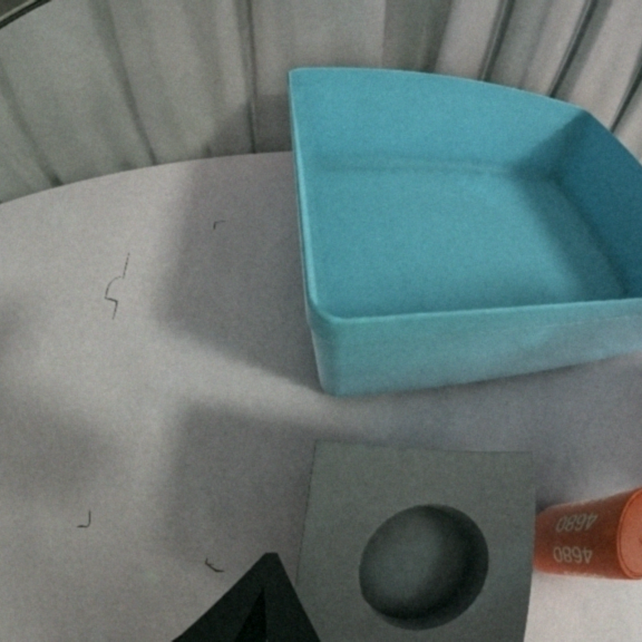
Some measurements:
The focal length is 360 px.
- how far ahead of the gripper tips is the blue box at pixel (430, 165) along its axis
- 273 millimeters
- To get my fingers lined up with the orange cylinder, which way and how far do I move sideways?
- right by 141 millimeters
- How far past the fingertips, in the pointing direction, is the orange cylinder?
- 44 millimeters
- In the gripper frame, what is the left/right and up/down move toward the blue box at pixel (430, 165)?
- right by 131 millimeters and up by 205 millimeters
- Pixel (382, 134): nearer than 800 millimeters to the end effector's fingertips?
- yes
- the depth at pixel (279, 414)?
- 210 millimeters
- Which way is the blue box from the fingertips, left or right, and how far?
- right by 131 millimeters
